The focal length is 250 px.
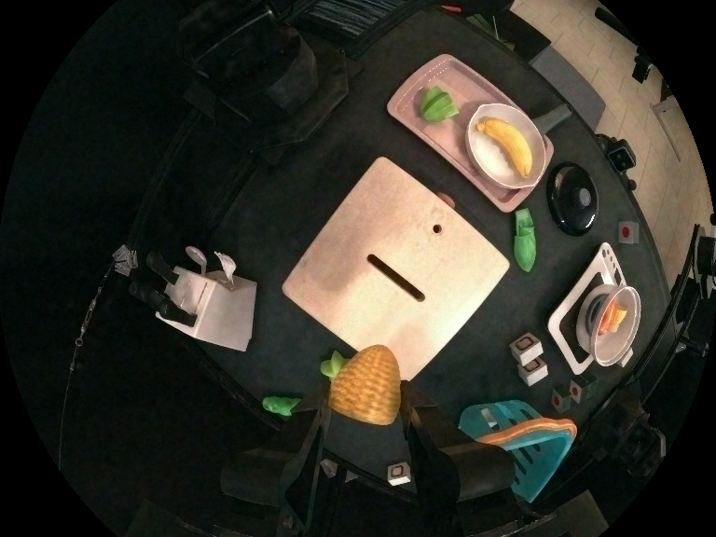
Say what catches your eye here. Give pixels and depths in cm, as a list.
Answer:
- black round lid (567, 209): 25.7 cm
- white pot (626, 330): 20.9 cm
- blue basket (543, 430): 20.0 cm
- yellow banana (516, 144): 23.6 cm
- yellow orange toy food (366, 392): 10.3 cm

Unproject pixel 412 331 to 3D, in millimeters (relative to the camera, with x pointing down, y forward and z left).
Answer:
(55, 209, -48)

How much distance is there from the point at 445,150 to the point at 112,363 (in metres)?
0.563

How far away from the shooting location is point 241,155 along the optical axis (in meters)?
0.315

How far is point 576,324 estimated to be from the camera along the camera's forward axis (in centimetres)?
25.4

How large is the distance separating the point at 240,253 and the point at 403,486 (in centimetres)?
54.6

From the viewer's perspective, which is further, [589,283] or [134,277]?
[134,277]

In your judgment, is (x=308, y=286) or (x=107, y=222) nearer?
(x=308, y=286)

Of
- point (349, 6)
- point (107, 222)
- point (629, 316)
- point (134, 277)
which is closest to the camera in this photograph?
point (629, 316)

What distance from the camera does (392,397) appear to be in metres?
0.105

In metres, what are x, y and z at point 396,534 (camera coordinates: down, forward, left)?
(0.502, 0.269, -0.073)

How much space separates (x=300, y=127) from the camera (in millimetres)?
273

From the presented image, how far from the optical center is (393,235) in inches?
7.86

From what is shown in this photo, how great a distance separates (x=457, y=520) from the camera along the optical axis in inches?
1.58

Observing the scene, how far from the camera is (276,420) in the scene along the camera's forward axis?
1.179ft

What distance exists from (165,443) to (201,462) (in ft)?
0.188

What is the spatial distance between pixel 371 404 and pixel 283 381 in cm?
31.0

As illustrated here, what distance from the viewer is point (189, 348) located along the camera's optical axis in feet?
1.158
